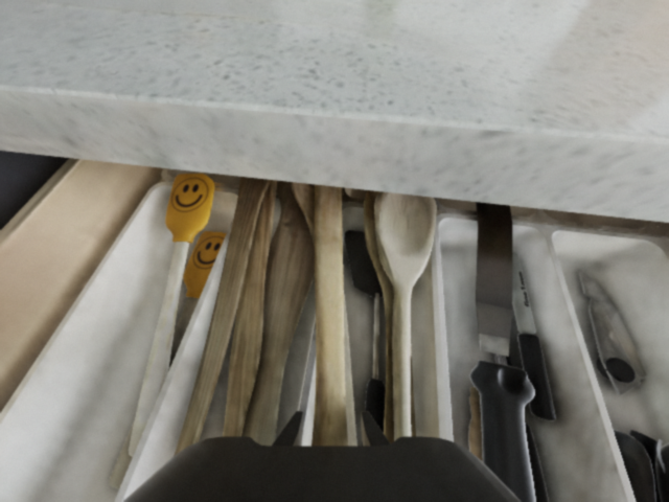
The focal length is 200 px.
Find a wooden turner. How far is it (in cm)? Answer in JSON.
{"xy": [198, 407], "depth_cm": 14.3}
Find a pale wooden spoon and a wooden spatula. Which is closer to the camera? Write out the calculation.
Pale wooden spoon: at (406, 227), depth: about 16.3 cm
Wooden spatula: at (332, 389), depth: about 11.5 cm
Comparison: 11.5 < 16.3
Closer: wooden spatula
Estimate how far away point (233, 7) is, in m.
0.11
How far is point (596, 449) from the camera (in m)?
0.12
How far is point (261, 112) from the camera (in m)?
0.08
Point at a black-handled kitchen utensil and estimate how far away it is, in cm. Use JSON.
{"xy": [498, 414], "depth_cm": 13.1}
